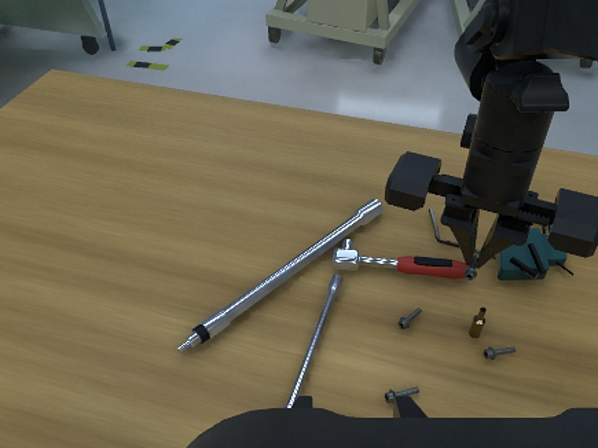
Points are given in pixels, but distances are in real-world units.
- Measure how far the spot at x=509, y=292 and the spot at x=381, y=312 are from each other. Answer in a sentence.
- Measured point to point, the spot at x=509, y=292 and the spot at x=381, y=312 are 14.5 centimeters apart.
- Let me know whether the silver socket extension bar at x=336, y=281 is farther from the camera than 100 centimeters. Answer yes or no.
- no
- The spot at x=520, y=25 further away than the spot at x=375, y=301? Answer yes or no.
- no
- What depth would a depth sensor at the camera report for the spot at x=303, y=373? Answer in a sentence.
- The range from the camera to the spot at x=303, y=373 is 51.1 centimeters.
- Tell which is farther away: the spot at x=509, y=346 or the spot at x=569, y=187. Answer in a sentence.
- Of the spot at x=509, y=346 and the spot at x=569, y=187, the more remote from the camera is the spot at x=569, y=187.
